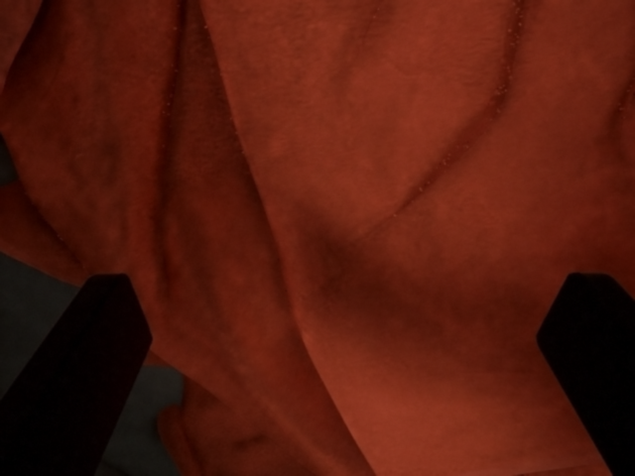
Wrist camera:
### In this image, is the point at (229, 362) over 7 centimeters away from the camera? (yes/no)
Yes

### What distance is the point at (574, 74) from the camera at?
12.4 centimeters

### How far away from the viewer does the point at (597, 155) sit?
13.0 centimeters

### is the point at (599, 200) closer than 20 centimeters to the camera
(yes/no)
Yes

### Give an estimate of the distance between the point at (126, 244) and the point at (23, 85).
5.8 centimeters

